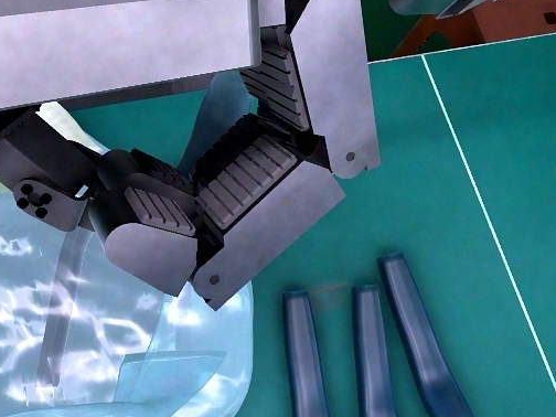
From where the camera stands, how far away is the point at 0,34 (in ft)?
0.36

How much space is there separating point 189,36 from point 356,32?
0.156ft

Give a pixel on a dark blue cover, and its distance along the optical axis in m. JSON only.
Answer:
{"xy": [405, 289], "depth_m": 0.389}

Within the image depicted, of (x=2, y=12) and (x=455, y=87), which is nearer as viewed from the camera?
(x=2, y=12)

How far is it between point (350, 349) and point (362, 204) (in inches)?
4.15

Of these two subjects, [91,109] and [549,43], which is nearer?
[91,109]

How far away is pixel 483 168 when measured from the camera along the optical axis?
1.455ft

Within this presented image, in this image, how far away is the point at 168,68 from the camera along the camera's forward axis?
125mm

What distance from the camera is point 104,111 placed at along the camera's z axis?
42.1 cm

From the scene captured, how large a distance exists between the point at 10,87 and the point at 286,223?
79 millimetres

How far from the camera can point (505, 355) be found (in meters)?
0.39

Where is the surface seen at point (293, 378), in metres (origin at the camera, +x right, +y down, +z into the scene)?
(0.010, 0.108, 0.358)

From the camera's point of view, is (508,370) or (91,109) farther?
(91,109)

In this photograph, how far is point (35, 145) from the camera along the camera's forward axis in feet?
0.71

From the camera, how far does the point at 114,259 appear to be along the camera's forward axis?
5.77 inches

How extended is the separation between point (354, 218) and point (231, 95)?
0.15 m

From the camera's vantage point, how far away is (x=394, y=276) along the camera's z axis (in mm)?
391

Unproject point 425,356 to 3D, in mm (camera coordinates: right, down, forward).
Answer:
(97, 98, 372)
